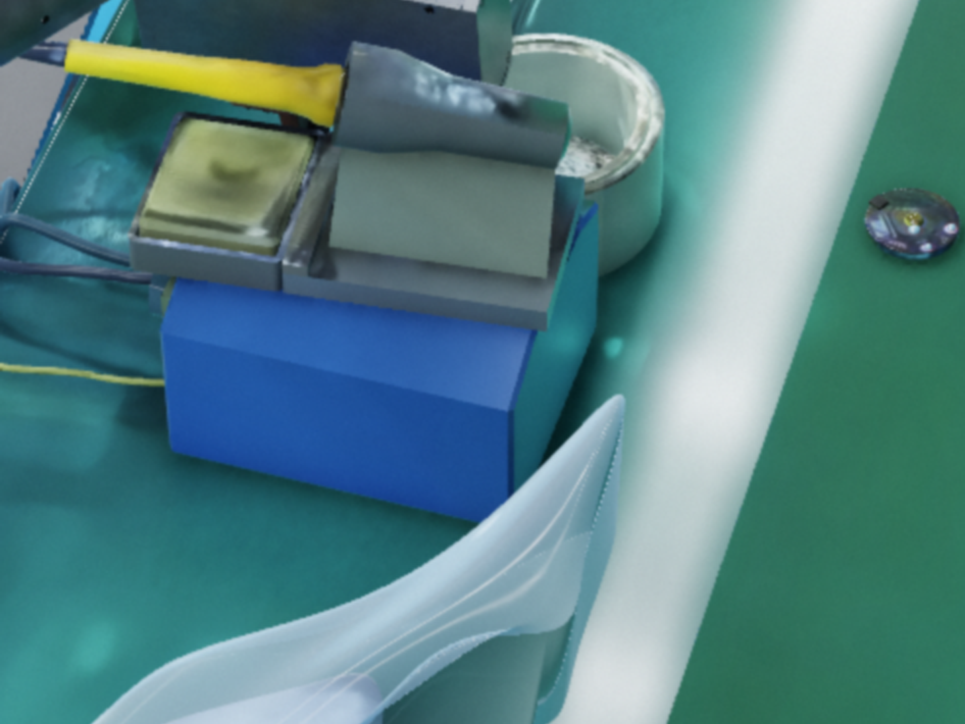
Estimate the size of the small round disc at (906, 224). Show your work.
True span ≈ 4.0 cm
Endpoints: (865, 224), (959, 224)
Span in the image = 959 − 865 = 94 px
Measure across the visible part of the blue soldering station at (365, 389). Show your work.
True span ≈ 17.1 cm
Endpoints: (168, 424), (586, 351)
Span in the image = √((586 − 168)² + (424 − 351)²) = 424 px
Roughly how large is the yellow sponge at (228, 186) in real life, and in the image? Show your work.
True span ≈ 5.6 cm
Endpoints: (157, 176), (298, 197)
Span in the image = √((298 − 157)² + (197 − 176)²) = 143 px
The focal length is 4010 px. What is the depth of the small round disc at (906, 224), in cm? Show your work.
Distance = focal length × true span ÷ span in the image = 4010 × 4.0 ÷ 94 = 170.6 cm
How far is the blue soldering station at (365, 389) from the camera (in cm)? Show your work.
Distance = focal length × true span ÷ span in the image = 4010 × 17.1 ÷ 424 = 161.7 cm
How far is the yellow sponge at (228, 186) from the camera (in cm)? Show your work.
Distance = focal length × true span ÷ span in the image = 4010 × 5.6 ÷ 143 = 157.0 cm
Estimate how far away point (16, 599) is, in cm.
154.7
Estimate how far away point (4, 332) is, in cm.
164.8
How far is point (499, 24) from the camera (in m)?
1.597
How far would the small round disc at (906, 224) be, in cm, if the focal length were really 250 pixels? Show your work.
Distance = focal length × true span ÷ span in the image = 250 × 4.0 ÷ 94 = 10.6 cm
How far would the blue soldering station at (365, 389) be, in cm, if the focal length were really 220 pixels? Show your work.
Distance = focal length × true span ÷ span in the image = 220 × 17.1 ÷ 424 = 8.9 cm
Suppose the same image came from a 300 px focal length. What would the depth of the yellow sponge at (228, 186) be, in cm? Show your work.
Distance = focal length × true span ÷ span in the image = 300 × 5.6 ÷ 143 = 11.7 cm
